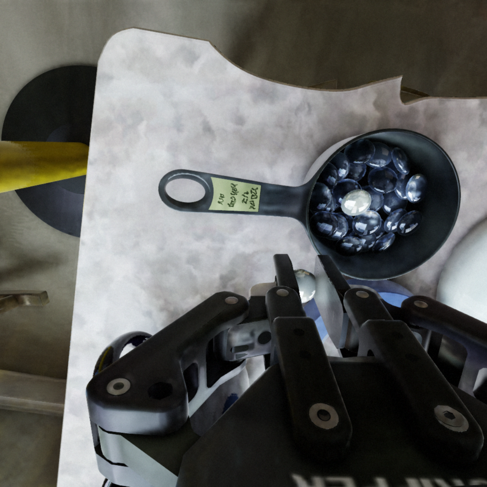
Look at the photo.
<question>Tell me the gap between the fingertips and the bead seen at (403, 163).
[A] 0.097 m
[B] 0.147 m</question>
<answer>A</answer>
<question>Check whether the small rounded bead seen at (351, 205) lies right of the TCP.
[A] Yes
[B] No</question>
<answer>A</answer>
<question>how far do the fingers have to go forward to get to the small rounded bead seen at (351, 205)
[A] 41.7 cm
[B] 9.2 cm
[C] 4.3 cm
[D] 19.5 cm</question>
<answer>C</answer>
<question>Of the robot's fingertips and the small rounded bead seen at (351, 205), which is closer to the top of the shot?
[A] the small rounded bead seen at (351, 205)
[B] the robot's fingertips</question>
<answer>A</answer>
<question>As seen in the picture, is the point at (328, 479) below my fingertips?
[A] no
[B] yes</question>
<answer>B</answer>
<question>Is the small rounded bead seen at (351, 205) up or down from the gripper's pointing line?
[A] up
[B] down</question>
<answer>A</answer>
